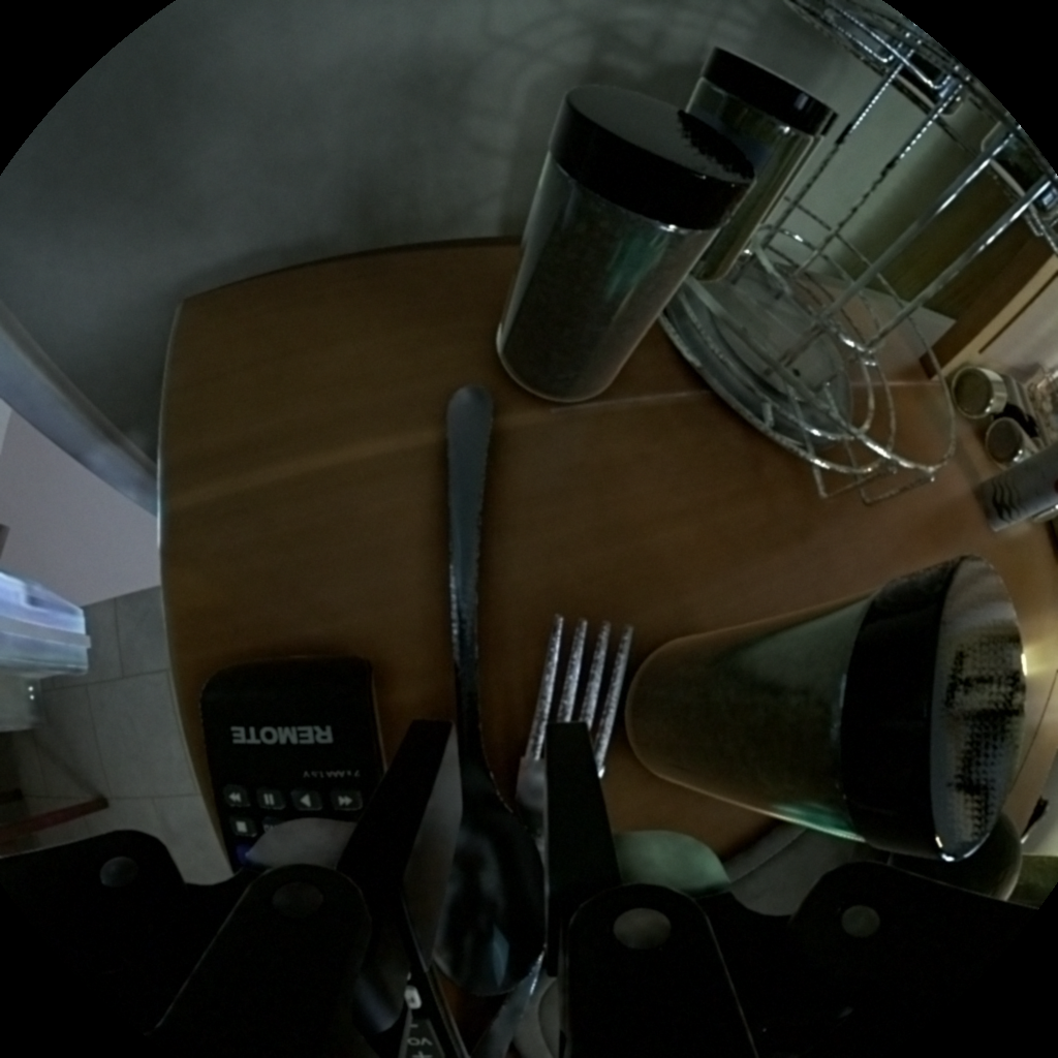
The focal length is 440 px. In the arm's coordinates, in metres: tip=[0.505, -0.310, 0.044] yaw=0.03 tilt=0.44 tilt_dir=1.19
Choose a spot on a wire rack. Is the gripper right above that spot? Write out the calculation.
Wire rack: pixel (771, 378)
Going straight down, the gripper lands at: (481, 737)
Offset right in the image ≈ 0.113 m
Offset up in the image ≈ 0.128 m
Image right, in the arm's axes = (cos(yaw), sin(yaw)) = (cos(0.03), sin(0.03)) = (1.000, 0.030)
Image up, in the arm's axes = (-sin(yaw), cos(yaw)) = (-0.030, 1.000)
Move = offset right × image right + offset up × image up = 0.113 × (1.000, 0.030) + 0.128 × (-0.030, 1.000) = (0.109, 0.131) m
Goal = tip + move = (0.505, -0.310) + (0.109, 0.131) = (0.614, -0.179) m
Distance to move = √(0.109² + 0.131²) = 0.170 m
Lined up (within 0.02 m)? 0.170 ≥ 0.02, so no
